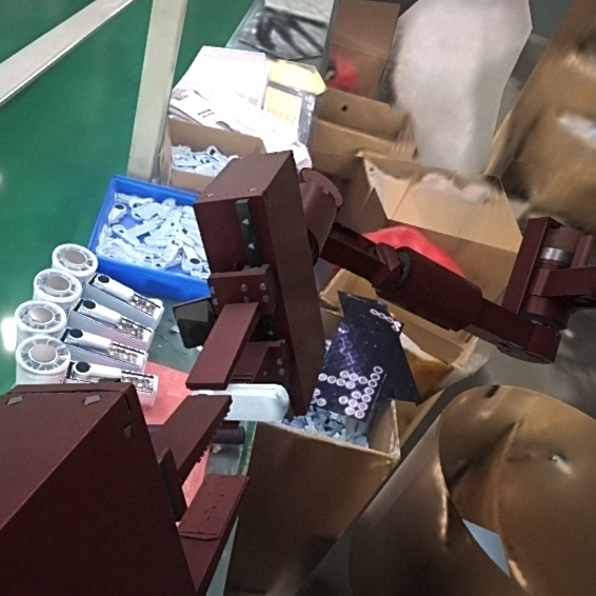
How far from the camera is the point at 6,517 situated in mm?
116

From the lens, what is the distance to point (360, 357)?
1.144 meters

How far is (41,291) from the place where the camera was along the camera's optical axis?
67.8 cm

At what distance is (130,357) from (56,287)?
12.0 cm

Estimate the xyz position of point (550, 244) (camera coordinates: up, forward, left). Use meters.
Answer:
(0.059, 0.772, -0.295)

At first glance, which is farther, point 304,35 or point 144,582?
point 304,35

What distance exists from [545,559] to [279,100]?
135.1 centimetres

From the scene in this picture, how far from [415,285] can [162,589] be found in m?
0.503

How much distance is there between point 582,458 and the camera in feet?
4.978

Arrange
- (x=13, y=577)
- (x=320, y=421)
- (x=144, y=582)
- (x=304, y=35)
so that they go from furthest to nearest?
(x=304, y=35)
(x=320, y=421)
(x=144, y=582)
(x=13, y=577)

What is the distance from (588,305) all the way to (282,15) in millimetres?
1605

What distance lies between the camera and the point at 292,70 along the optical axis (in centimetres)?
172.1

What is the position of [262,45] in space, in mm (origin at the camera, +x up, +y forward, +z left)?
(698, 1794, 106)

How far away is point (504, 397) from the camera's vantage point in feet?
4.860

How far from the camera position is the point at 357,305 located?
1.262m

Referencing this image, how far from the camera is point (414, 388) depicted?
1124 mm

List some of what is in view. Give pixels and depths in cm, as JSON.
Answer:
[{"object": "dark sheet", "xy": [351, 351], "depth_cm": 115.4}]

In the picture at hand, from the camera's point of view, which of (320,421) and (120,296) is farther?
(320,421)
